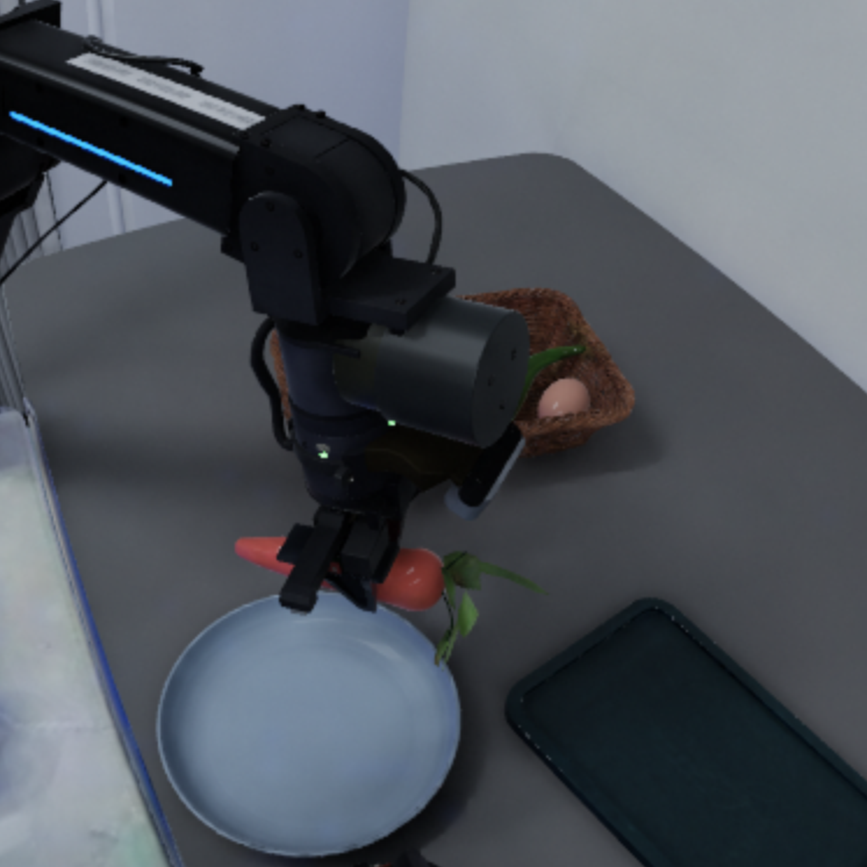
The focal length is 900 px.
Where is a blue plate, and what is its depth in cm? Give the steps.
Position in the image: (326, 684)
Opposite edges: (158, 740), (460, 709)
Span in pixels = √((460 − 158)² + (740 − 709)²) = 304 px
Physical span ≈ 20.0 cm
Distance = focal length × physical span / span in pixels = 900 × 20.0 / 304 = 59.2 cm
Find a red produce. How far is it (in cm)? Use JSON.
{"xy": [417, 568], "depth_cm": 51.4}
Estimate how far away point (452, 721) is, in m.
0.572
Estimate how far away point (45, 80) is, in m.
0.345
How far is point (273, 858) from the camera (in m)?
0.516
